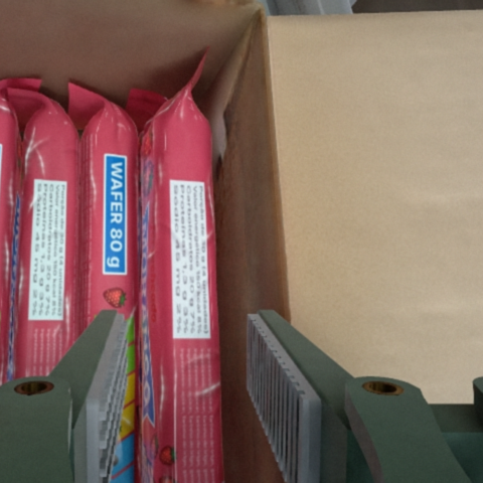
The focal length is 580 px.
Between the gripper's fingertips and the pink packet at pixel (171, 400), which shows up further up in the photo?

The gripper's fingertips.

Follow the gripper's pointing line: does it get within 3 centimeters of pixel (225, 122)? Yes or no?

No.

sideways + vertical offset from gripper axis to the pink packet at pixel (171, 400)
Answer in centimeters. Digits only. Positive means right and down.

[-0.4, 3.4]

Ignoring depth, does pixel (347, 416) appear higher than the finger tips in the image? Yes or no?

No.

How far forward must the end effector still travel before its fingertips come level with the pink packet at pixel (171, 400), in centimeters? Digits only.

5.1

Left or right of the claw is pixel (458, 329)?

right

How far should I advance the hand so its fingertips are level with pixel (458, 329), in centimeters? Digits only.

2.9

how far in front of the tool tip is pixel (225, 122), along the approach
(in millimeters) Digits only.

102

